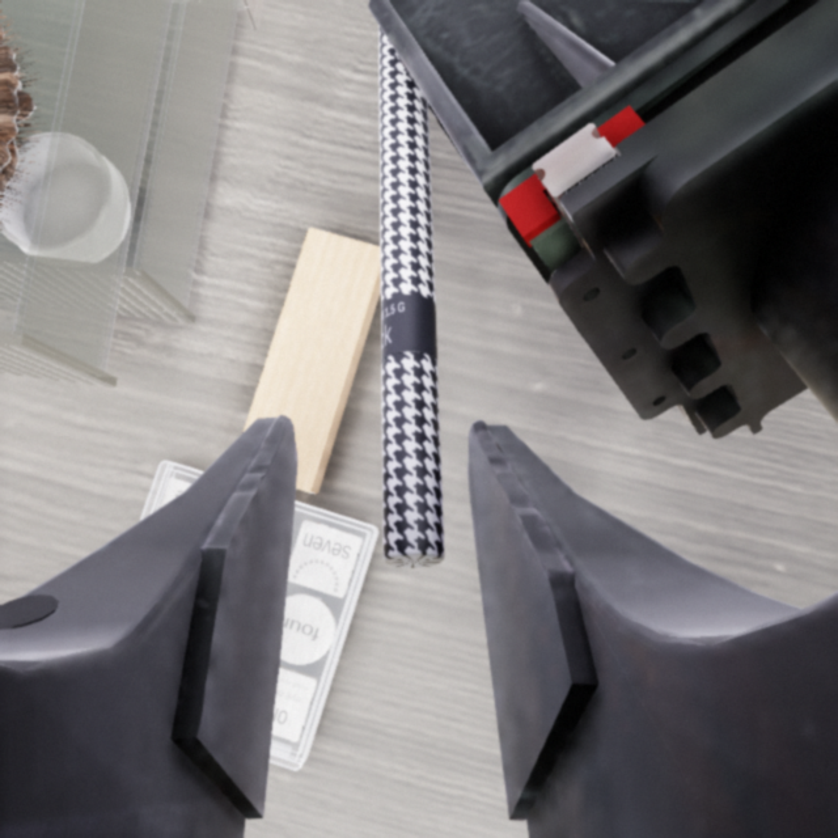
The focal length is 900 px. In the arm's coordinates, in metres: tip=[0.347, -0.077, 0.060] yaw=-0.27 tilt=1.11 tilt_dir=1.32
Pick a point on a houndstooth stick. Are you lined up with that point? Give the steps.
Houndstooth stick: pixel (410, 270)
Where the gripper would land, going straight down: (383, 416)
Error right in the image ≈ 0.004 m
Error up in the image ≈ 0.026 m
Image right, in the arm's axes = (cos(yaw), sin(yaw)) = (cos(-0.27), sin(-0.27)) = (0.964, -0.267)
Image up, in the arm's axes = (-sin(yaw), cos(yaw)) = (0.267, 0.964)
Move = error right × image right + error up × image up = 0.004 × (0.964, -0.267) + 0.026 × (0.267, 0.964) = (0.011, 0.024) m
New position = tip + move = (0.347, -0.077) + (0.011, 0.024) = (0.358, -0.053) m
Distance to move = √(0.011² + 0.024²) = 0.026 m
Lined up (within 0.02 m)? 0.026 ≥ 0.02, so no
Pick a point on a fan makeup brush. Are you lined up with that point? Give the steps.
Fan makeup brush: pixel (20, 111)
Where the gripper would land, going straight down: (383, 416)
Error right in the image ≈ -0.089 m
Error up in the image ≈ 0.081 m
Image right, in the arm's axes = (cos(yaw), sin(yaw)) = (cos(-0.27), sin(-0.27)) = (0.964, -0.267)
Image up, in the arm's axes = (-sin(yaw), cos(yaw)) = (0.267, 0.964)
Move = error right × image right + error up × image up = -0.089 × (0.964, -0.267) + 0.081 × (0.267, 0.964) = (-0.064, 0.102) m
New position = tip + move = (0.347, -0.077) + (-0.064, 0.102) = (0.283, 0.025) m
Distance to move = √((-0.064)² + 0.102²) = 0.120 m
Lined up (within 0.02 m)? 0.120 ≥ 0.02, so no
